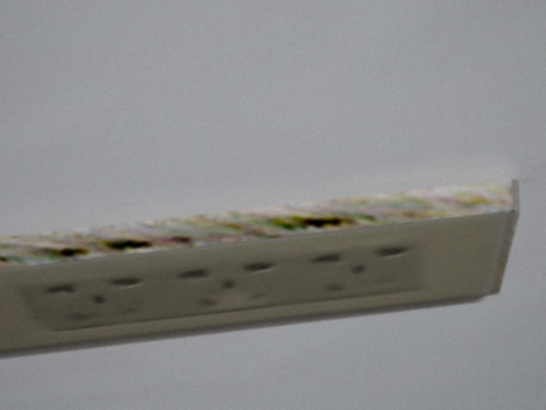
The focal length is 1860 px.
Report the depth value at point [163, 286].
19.6 inches
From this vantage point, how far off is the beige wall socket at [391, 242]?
19.1 inches
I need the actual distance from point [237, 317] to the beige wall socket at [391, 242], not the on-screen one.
2.7 inches
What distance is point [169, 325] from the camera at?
21.0 inches
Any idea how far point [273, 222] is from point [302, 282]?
1.6 inches
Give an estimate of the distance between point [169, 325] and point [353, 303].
2.1 inches
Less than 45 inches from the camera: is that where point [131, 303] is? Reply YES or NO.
YES
